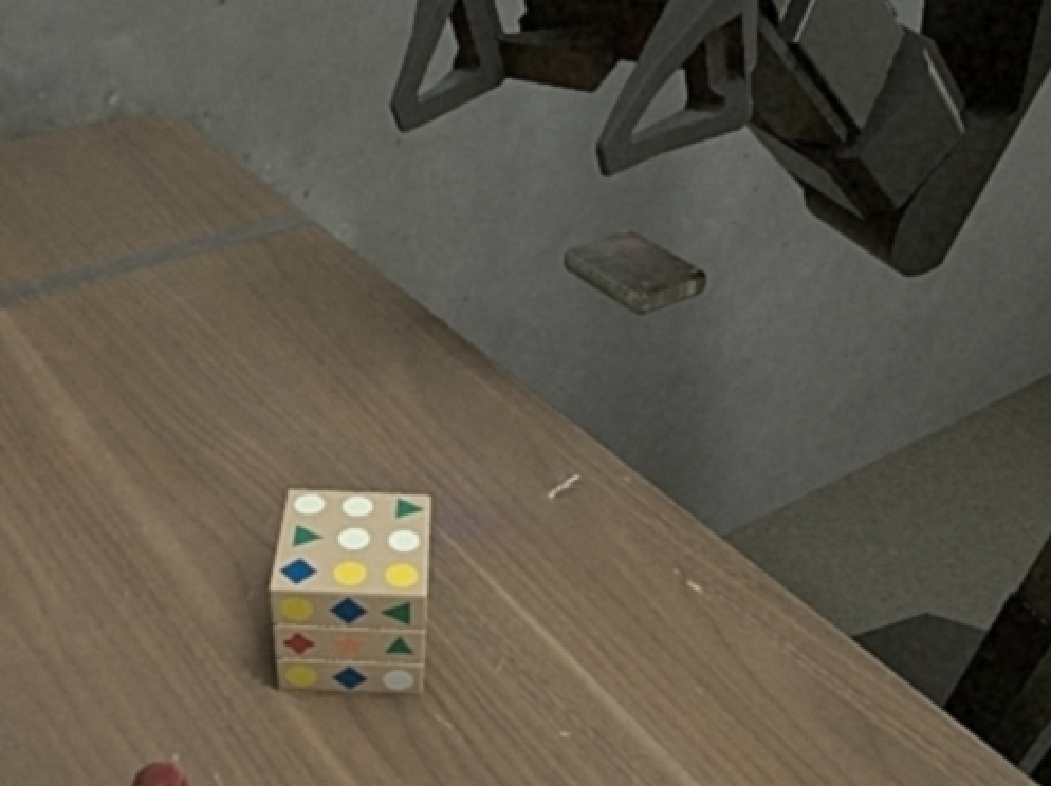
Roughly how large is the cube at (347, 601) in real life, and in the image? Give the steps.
Real span ≈ 7.8 cm
Endpoints: (344, 692), (352, 492)
Span in pixels = sqrt((352 - 344)^2 + (692 - 492)^2) = 200 px
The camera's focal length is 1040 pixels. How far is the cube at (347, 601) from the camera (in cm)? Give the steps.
Depth = focal length * real span / span in pixels = 1040 * 7.8 / 200 = 40.6 cm
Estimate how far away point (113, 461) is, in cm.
50.7
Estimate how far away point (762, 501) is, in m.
1.822
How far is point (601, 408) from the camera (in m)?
1.398
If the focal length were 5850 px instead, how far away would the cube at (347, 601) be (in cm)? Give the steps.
Depth = focal length * real span / span in pixels = 5850 * 7.8 / 200 = 228.2 cm
